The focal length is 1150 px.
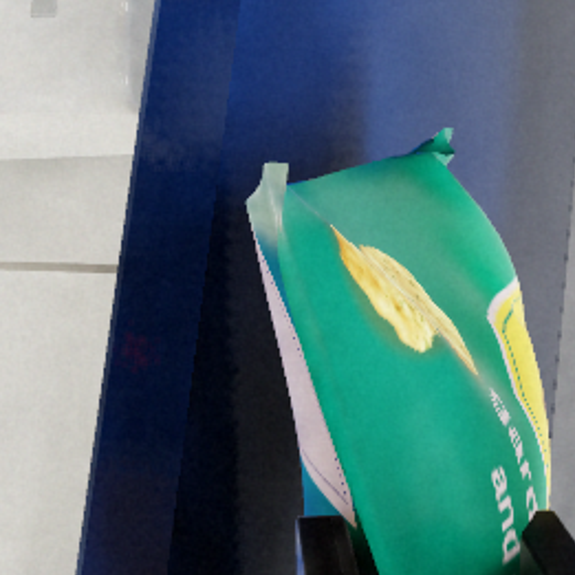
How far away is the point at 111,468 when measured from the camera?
21.3 cm

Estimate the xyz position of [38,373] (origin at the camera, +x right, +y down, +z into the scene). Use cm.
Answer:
(-14.1, 4.9, 64.8)

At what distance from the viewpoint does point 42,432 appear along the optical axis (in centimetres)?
63.9

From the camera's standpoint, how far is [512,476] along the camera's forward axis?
0.518ft

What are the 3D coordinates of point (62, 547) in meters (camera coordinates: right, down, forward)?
(-0.122, 0.142, 0.619)

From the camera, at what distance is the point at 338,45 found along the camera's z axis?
0.879ft

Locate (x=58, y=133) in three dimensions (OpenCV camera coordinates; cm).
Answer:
(-12.5, -8.4, 62.6)

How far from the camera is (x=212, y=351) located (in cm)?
21.7

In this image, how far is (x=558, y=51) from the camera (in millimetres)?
486

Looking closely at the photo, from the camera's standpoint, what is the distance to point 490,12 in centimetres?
38.7

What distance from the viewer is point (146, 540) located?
0.679 ft

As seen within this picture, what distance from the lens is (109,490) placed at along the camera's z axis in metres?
0.21
